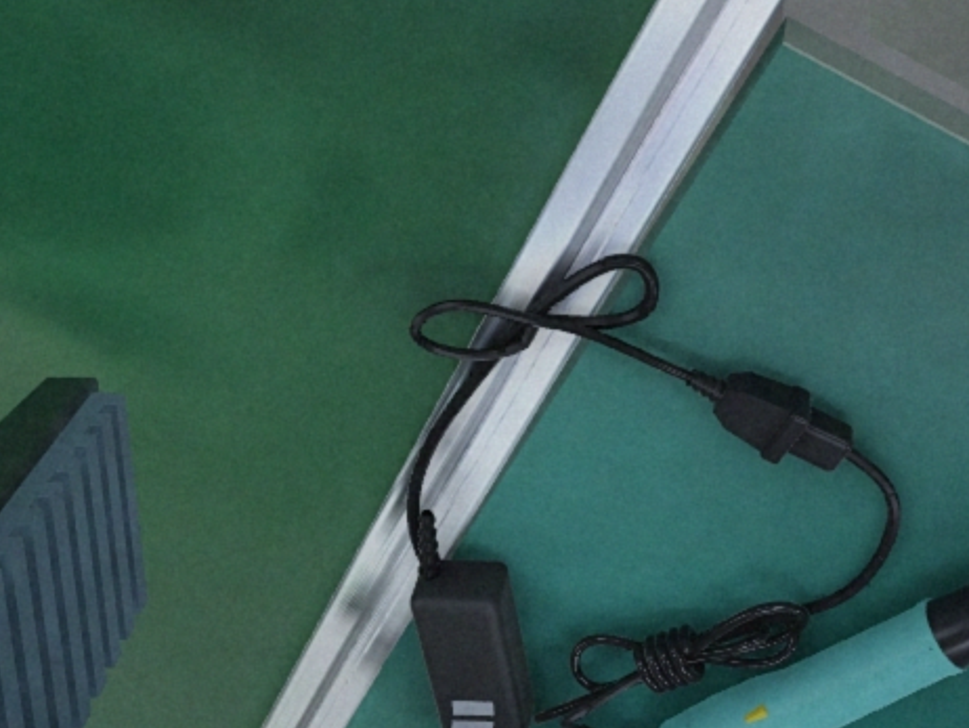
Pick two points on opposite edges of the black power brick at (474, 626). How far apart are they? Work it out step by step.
Actual size ≈ 5.0 cm
Endpoints: (419, 638), (517, 618)
Size in pixels = √((517 − 419)² + (638 − 618)²) = 100 px
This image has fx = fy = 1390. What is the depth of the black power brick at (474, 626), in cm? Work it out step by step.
Distance from the camera = focal length × actual size ÷ size in pixels = 1390 × 5.0 ÷ 100 = 69.5 cm
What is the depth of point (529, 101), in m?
0.566
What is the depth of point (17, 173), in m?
0.631
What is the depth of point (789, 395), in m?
0.600
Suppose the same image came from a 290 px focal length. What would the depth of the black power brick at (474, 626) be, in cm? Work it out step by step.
Distance from the camera = focal length × actual size ÷ size in pixels = 290 × 5.0 ÷ 100 = 14.5 cm
